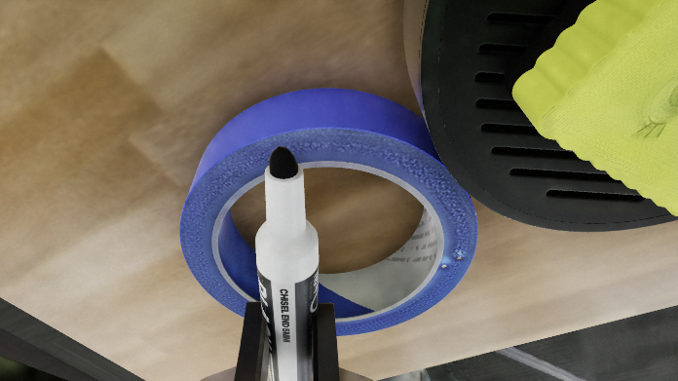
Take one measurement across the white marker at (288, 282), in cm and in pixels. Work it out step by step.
True size: about 1.6 cm
Edges: (259, 282), (318, 282)
Apparent size = 318 - 259 = 59 px
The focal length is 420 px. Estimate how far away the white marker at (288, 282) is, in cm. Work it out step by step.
Depth = focal length * true size / apparent size = 420 * 1.6 / 59 = 11.4 cm
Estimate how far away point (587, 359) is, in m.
1.616
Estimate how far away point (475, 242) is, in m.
0.143
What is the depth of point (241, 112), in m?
0.141
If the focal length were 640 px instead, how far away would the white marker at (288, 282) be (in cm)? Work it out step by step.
Depth = focal length * true size / apparent size = 640 * 1.6 / 59 = 17.4 cm
